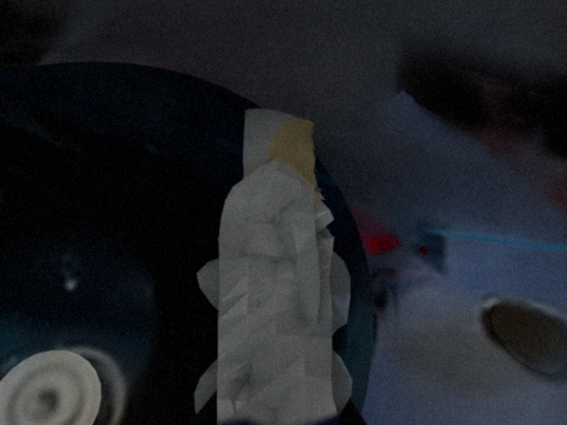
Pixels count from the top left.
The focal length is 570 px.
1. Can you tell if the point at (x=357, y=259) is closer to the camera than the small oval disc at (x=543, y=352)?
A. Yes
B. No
A.
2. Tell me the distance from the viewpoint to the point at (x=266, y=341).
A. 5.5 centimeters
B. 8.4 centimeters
B.
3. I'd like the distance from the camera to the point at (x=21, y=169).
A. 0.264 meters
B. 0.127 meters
A.
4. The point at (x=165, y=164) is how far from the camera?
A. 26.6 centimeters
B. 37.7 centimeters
A.
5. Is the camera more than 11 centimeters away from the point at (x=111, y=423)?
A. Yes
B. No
A.
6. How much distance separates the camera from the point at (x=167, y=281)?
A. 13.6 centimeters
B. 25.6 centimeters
B.
